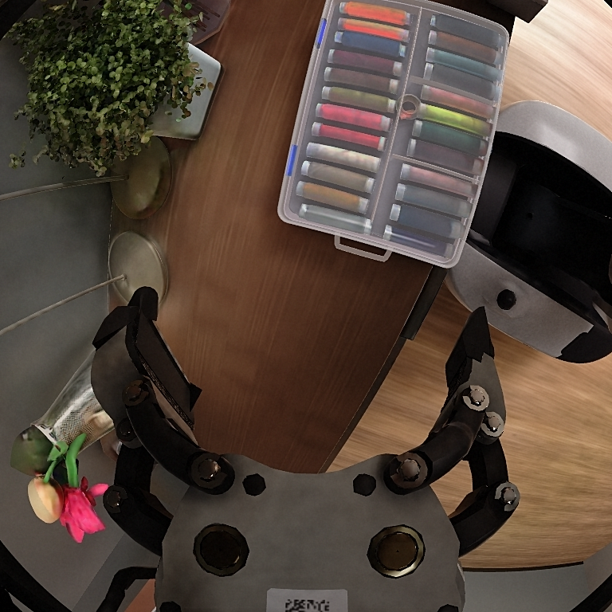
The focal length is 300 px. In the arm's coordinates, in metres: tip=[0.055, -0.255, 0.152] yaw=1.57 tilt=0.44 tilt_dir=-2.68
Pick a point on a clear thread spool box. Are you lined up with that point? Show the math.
Clear thread spool box: at (389, 71)
Going straight down, the gripper lands at: (352, 238)
Gap right in the image ≈ 0.038 m
Gap up in the image ≈ 0.147 m
Image right, in the arm's axes = (cos(yaw), sin(yaw)) = (cos(1.57), sin(1.57)) = (0.001, 1.000)
Image up, in the arm's axes = (-sin(yaw), cos(yaw)) = (-1.000, 0.001)
Move = gap right * image right + gap up * image up = 0.038 * (0.001, 1.000) + 0.147 * (-1.000, 0.001) = (-0.147, 0.038) m
Goal = tip + move = (0.055, -0.255) + (-0.147, 0.038) = (-0.092, -0.217) m
Distance to move = sqrt((-0.147)^2 + 0.038^2) = 0.152 m
Lined up (within 0.02 m)? 0.152 >= 0.02, so no
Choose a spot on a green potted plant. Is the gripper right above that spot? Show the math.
Green potted plant: at (117, 81)
Going straight down, the gripper lands at: (352, 238)
Gap right in the image ≈ -0.135 m
Gap up in the image ≈ 0.141 m
Image right, in the arm's axes = (cos(yaw), sin(yaw)) = (cos(1.57), sin(1.57)) = (0.001, 1.000)
Image up, in the arm's axes = (-sin(yaw), cos(yaw)) = (-1.000, 0.001)
Move = gap right * image right + gap up * image up = -0.135 * (0.001, 1.000) + 0.141 * (-1.000, 0.001) = (-0.141, -0.135) m
Goal = tip + move = (0.055, -0.255) + (-0.141, -0.135) = (-0.086, -0.390) m
Distance to move = sqrt((-0.141)^2 + (-0.135)^2) = 0.195 m
Lined up (within 0.02 m)? 0.195 >= 0.02, so no
